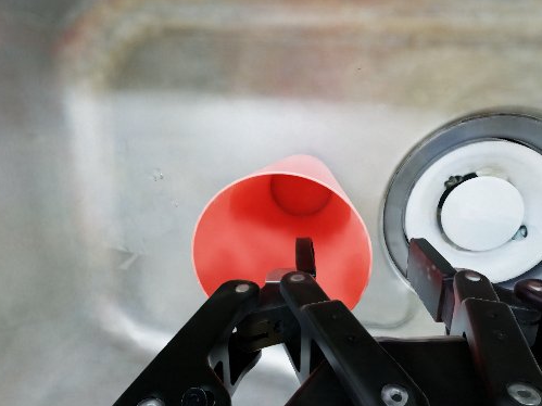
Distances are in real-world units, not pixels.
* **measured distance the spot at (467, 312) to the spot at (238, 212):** 6.4 in
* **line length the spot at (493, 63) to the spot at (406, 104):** 2.7 in
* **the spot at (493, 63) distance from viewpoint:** 10.0 in
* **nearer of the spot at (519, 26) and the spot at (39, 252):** the spot at (519, 26)
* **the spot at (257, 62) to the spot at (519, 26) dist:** 7.9 in
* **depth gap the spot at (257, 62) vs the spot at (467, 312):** 7.9 in
